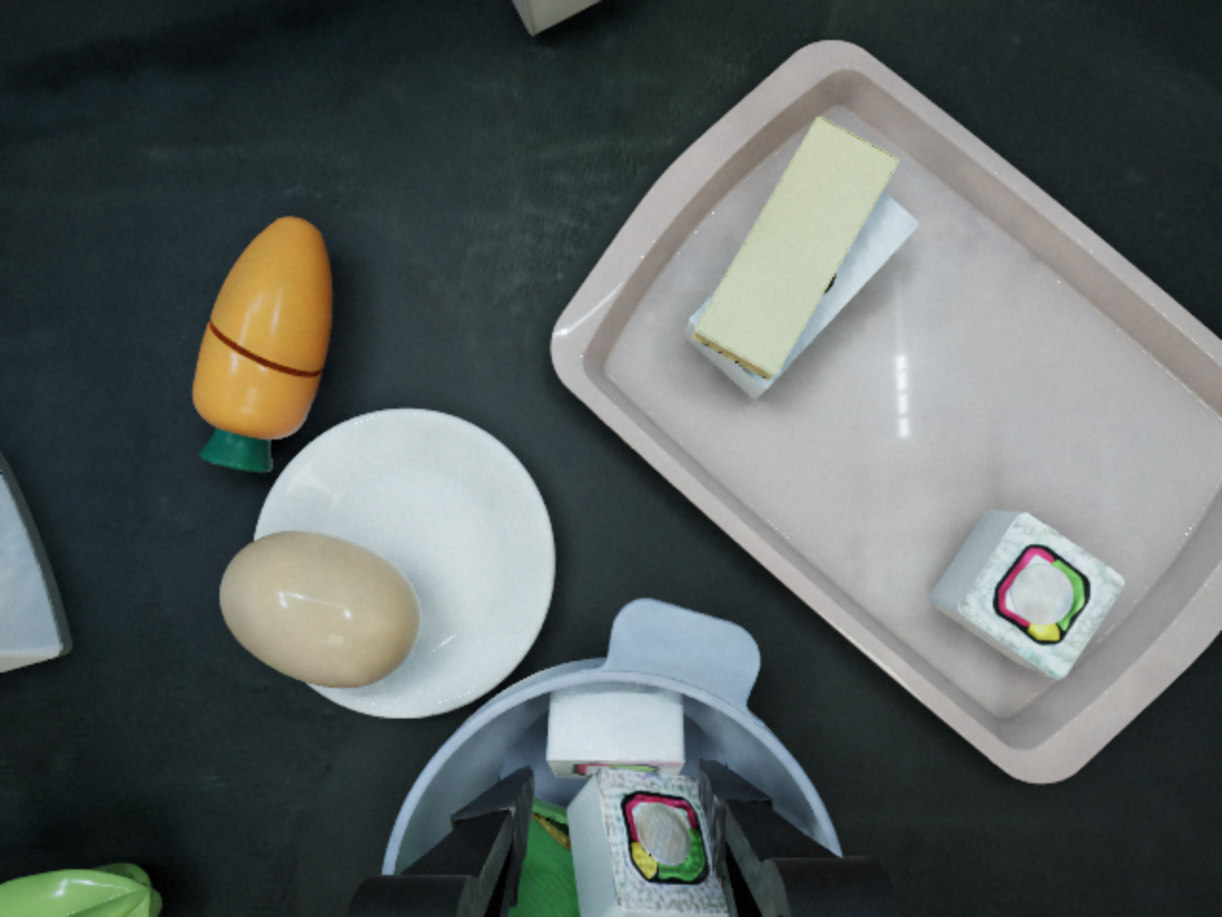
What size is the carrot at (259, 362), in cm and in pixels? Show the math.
True span ≈ 8.0 cm
Edges: (234, 467), (296, 217)
Span in pixels = √((296 − 234)² + (467 − 217)²) = 258 px
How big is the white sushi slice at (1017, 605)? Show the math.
True span ≈ 4.0 cm
Edges: (991, 645), (1063, 537)
Span in pixels = √((1063 − 991)² + (645 − 537)²) = 130 px
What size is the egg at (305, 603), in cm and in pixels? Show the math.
True span ≈ 5.7 cm
Edges: (223, 576), (417, 641)
Span in pixels = √((417 − 223)² + (641 − 576)²) = 205 px
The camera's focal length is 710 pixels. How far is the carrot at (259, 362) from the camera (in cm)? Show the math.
Depth = focal length × true span / span in pixels = 710 × 8.0 / 258 = 22.0 cm
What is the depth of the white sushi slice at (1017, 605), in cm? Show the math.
Depth = focal length × true span / span in pixels = 710 × 4.0 / 130 = 21.8 cm
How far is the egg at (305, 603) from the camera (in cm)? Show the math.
Depth = focal length × true span / span in pixels = 710 × 5.7 / 205 = 19.7 cm
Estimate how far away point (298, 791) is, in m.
0.239
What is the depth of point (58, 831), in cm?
24.0
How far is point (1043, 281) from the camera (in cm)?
24.0
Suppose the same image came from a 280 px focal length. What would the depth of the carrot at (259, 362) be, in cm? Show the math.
Depth = focal length × true span / span in pixels = 280 × 8.0 / 258 = 8.7 cm
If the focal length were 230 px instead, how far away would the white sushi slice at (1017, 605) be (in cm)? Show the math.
Depth = focal length × true span / span in pixels = 230 × 4.0 / 130 = 7.1 cm
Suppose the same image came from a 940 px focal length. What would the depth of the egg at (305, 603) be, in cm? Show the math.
Depth = focal length × true span / span in pixels = 940 × 5.7 / 205 = 26.1 cm
